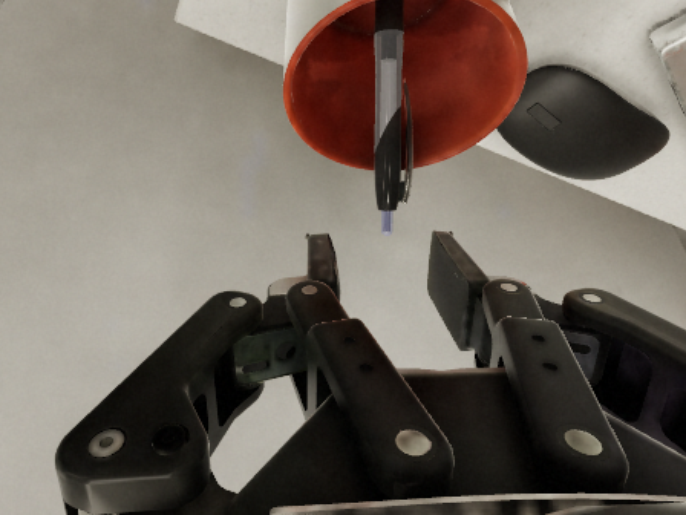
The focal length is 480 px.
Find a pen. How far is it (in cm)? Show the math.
Position in the image: (385, 134)
Endpoints: (393, 29), (393, 211)
Size in pixels = 211 - 29 = 182 px
True size: about 7.0 cm
Distance = focal length * true size / size in pixels = 480 * 7.0 / 182 = 18.5 cm
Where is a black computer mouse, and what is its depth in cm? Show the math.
Position in the image: (550, 127)
Endpoints: (559, 176), (610, 83)
Size in pixels = sqrt((610 - 559)^2 + (176 - 83)^2) = 106 px
True size: about 6.7 cm
Distance = focal length * true size / size in pixels = 480 * 6.7 / 106 = 30.3 cm
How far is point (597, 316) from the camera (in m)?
0.11
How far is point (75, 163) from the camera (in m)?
0.27
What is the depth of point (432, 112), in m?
0.21
